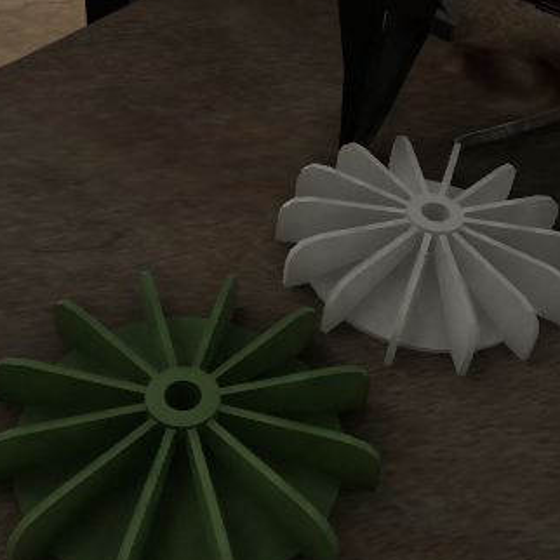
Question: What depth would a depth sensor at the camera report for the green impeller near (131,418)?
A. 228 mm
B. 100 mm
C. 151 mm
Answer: A

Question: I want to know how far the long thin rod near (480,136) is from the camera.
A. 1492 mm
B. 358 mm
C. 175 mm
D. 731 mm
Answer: B

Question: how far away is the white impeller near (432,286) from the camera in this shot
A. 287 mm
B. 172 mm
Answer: A

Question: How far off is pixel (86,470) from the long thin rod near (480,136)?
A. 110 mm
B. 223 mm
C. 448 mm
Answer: B

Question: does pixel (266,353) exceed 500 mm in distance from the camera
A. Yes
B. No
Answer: B

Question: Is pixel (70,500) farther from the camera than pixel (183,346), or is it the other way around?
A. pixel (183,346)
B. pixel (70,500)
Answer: A

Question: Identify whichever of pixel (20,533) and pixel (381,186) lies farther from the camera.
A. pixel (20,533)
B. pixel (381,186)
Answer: B

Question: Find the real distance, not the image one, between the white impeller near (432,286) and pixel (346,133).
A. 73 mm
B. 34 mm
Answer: A

